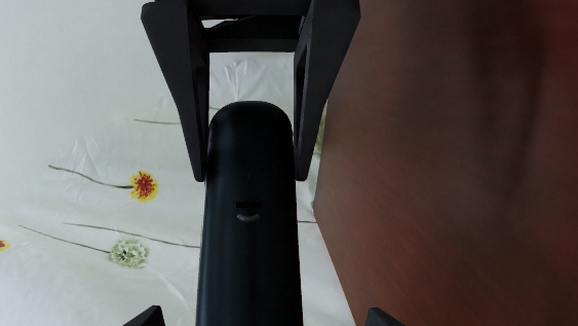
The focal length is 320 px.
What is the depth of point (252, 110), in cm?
14.7
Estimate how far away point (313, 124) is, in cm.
12.6
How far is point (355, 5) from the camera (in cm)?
10.5
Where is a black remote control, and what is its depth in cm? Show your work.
Location: (262, 226)
Opposite edges: (199, 261), (299, 261)
Size in the image = 299 - 199 = 100 px
True size ≈ 4.0 cm
Distance from the camera = focal length × true size / size in the image = 320 × 4.0 / 100 = 12.8 cm
